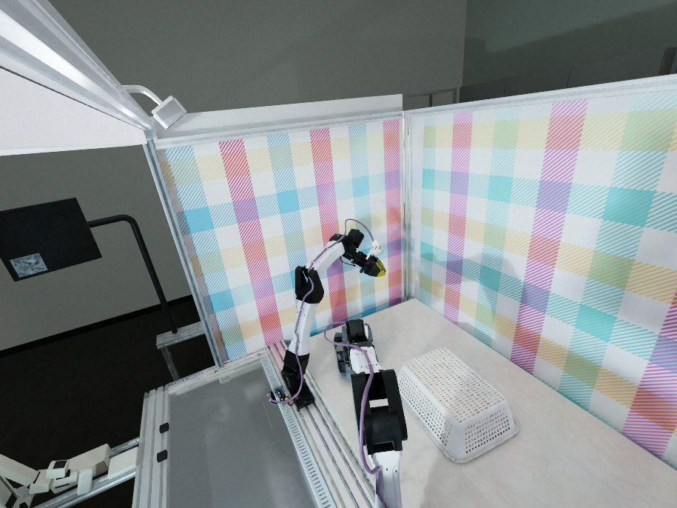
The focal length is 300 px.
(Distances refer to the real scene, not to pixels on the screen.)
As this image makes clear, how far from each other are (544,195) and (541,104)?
25.8 cm

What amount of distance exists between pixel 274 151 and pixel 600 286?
1131 millimetres

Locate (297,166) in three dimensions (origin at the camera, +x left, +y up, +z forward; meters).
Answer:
(0.167, 0.352, 1.219)

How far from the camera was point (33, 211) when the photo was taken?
1095mm

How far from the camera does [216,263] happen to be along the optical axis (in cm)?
118.8

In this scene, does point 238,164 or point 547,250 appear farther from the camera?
point 238,164

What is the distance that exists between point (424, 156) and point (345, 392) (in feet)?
3.37

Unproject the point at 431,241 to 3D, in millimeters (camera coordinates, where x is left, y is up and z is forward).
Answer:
(-435, 58, 1455)

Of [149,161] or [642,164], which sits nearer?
[642,164]

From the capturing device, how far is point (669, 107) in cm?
68.2

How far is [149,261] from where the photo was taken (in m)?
1.41

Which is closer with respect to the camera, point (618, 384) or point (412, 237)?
point (618, 384)

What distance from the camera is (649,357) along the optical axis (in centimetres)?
83.1

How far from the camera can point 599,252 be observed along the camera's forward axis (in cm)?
86.7

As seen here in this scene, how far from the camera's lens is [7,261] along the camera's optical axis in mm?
1080

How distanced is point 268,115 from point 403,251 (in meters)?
0.92

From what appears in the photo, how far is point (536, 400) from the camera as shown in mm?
1037
